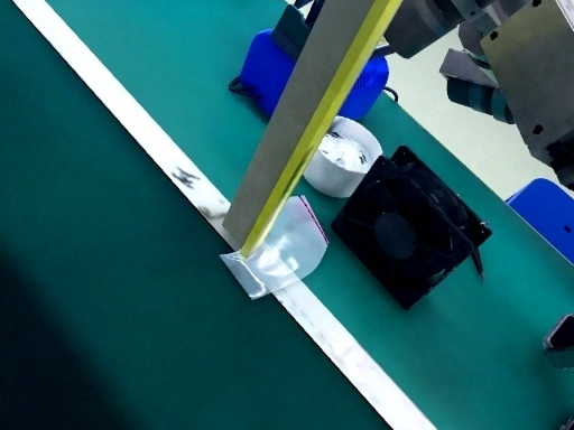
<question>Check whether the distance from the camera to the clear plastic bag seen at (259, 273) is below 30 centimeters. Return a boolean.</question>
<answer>false</answer>
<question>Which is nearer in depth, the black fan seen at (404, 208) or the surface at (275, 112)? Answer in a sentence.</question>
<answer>The surface at (275, 112) is closest.</answer>
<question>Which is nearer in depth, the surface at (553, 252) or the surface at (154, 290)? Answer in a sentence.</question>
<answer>Pretty sure it's the surface at (154, 290).</answer>
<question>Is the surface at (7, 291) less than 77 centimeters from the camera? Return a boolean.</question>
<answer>true</answer>
